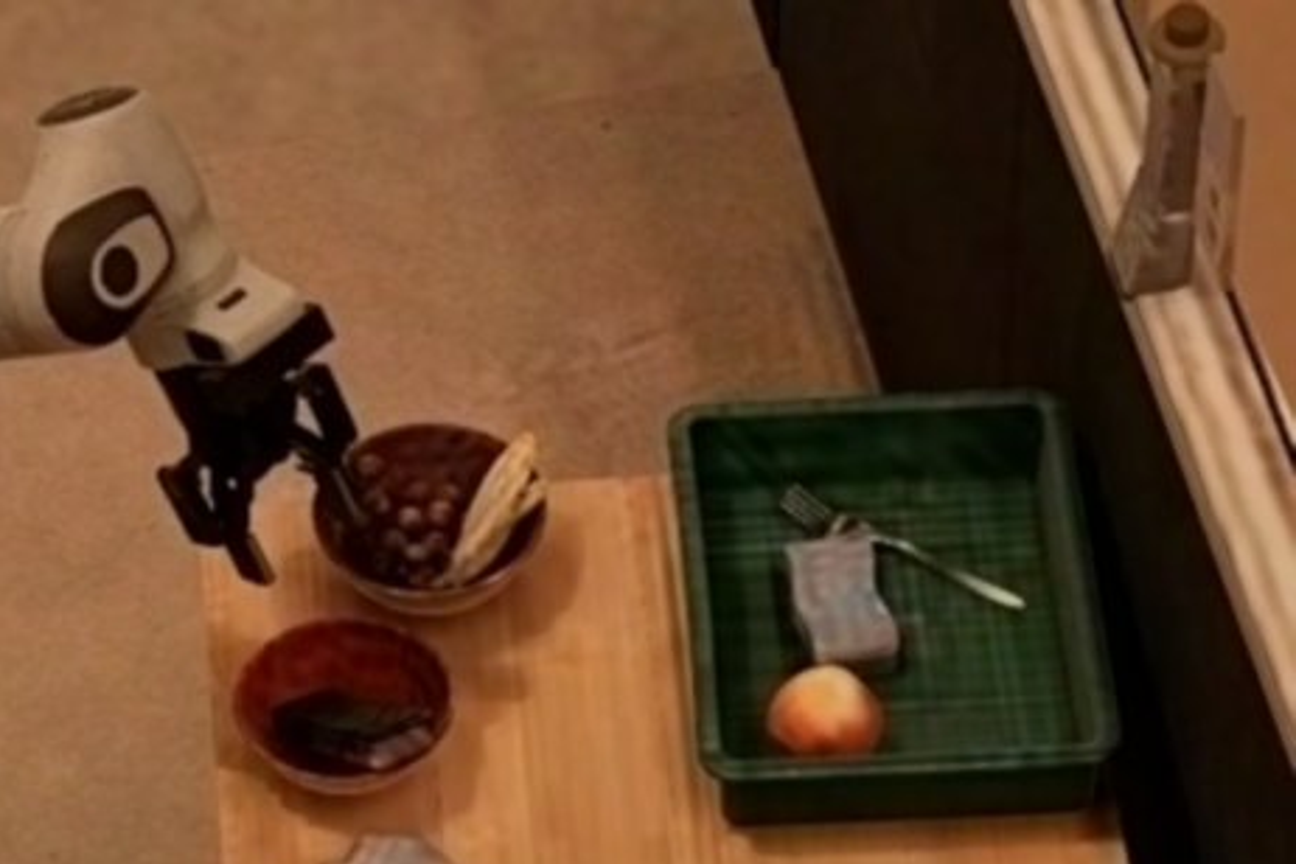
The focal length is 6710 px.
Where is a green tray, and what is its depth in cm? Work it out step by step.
Position in the image: (986, 705)
Edge pixels: (687, 619), (1098, 595)
Span in the image = √((1098 - 687)² + (619 - 595)²) = 412 px
Real span ≈ 27.5 cm
Distance = focal length · real span / span in the image = 6710 · 27.5 / 412 = 447.9 cm
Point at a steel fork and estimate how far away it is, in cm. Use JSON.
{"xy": [1005, 598], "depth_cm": 456.9}
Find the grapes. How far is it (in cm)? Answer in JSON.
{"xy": [408, 570], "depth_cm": 457.1}
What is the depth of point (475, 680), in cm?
454.3
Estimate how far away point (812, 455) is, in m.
4.62
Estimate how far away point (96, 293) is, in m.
4.16
